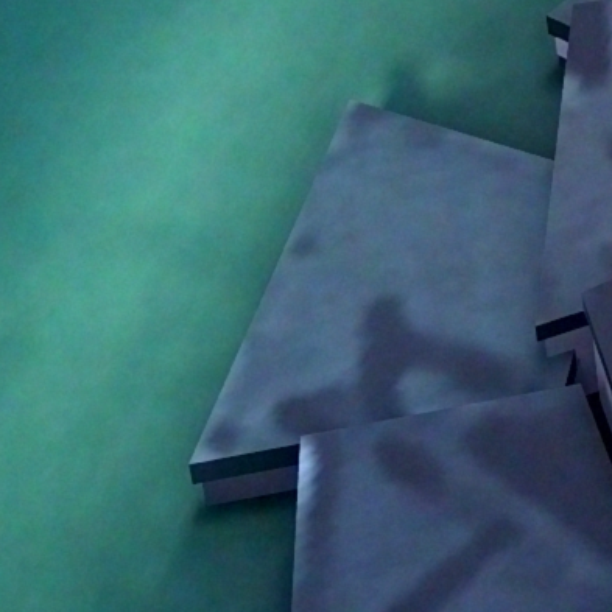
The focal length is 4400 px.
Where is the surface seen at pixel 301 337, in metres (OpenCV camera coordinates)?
(-0.001, 0.004, 0.527)

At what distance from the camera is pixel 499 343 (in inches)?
20.56

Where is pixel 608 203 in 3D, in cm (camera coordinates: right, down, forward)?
(3.6, -1.2, 52.8)

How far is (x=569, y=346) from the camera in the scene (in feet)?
1.704

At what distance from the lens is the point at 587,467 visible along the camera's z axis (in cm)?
50.3

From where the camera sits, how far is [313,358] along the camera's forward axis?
0.524 metres

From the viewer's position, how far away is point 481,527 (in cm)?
49.8

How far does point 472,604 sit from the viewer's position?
49.0 centimetres

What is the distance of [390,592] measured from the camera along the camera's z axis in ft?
1.616

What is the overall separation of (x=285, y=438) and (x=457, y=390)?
2.1 centimetres

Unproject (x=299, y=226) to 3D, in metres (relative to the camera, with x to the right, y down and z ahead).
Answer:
(-0.001, -0.010, 0.541)

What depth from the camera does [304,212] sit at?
54.3 cm

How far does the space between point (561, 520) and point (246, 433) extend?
42mm

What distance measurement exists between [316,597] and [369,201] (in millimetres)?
67

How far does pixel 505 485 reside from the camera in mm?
502
